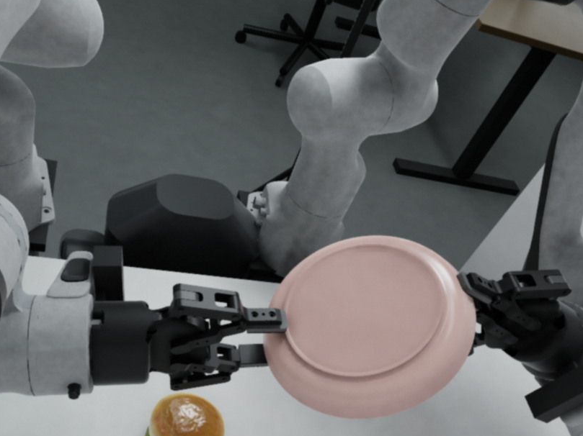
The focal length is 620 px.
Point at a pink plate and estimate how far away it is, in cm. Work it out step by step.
Position in the image: (400, 308)
Endpoints: (275, 378), (457, 279)
Span in the image = √((457 - 275)² + (378 - 279)²) = 207 px
Physical span ≈ 18.7 cm
Depth = focal length · physical span / span in the image = 620 · 18.7 / 207 = 56.0 cm
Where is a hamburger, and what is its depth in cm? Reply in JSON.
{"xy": [194, 435], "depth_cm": 66.6}
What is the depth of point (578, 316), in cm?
64.7
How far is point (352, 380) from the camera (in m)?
0.522
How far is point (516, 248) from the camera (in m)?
1.133
